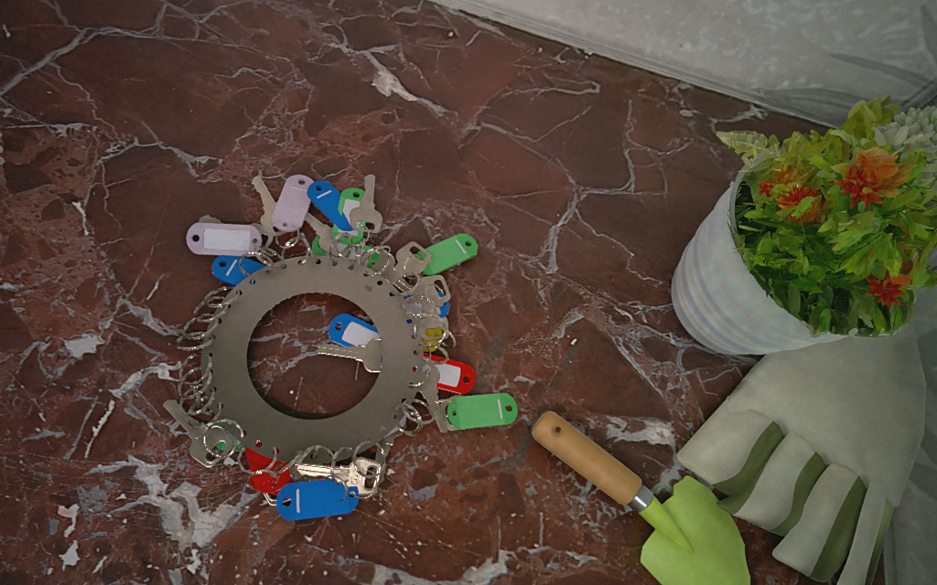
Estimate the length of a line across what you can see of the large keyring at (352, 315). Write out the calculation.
Actual span ≈ 23.0 cm
Edge pixels: (172, 416), (477, 247)
Span in the image = sqrt((477 - 172)^2 + (416 - 247)^2) = 349 px
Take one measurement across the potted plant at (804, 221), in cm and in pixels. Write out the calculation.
Actual span ≈ 13.0 cm
Edge pixels: (804, 135), (804, 347)
Span in the image = 347 - 135 = 212 px
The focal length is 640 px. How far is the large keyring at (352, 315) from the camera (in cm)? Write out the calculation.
Distance = focal length * actual span / span in the image = 640 * 23.0 / 349 = 42.2 cm
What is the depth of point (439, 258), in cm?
46.3
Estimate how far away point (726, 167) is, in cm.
55.5
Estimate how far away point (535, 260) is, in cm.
48.5
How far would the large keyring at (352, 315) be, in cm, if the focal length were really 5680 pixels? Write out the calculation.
Distance = focal length * actual span / span in the image = 5680 * 23.0 / 349 = 374.3 cm
